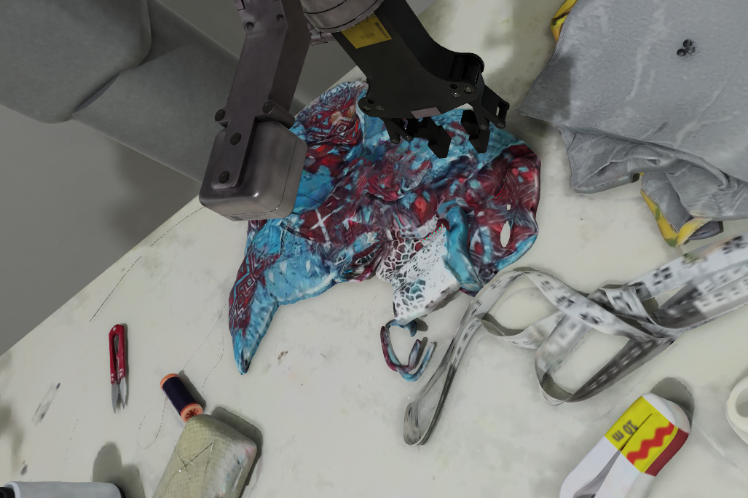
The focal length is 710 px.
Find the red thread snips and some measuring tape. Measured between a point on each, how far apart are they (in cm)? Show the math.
Red thread snips: pixel (116, 388), depth ≈ 78.2 cm
Measuring tape: pixel (716, 292), depth ≈ 48.4 cm
Offset across the image ≈ 56.5 cm
Depth offset = 78.2 - 48.4 = 29.8 cm
Total distance = √(offset across the image² + depth offset²) = √(56.5² + 29.8²) = 63.9 cm
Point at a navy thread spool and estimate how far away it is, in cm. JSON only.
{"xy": [181, 392], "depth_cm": 71.0}
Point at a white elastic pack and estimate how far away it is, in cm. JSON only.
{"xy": [631, 466], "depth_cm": 43.9}
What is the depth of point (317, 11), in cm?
39.6
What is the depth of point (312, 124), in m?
0.762
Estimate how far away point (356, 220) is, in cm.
65.8
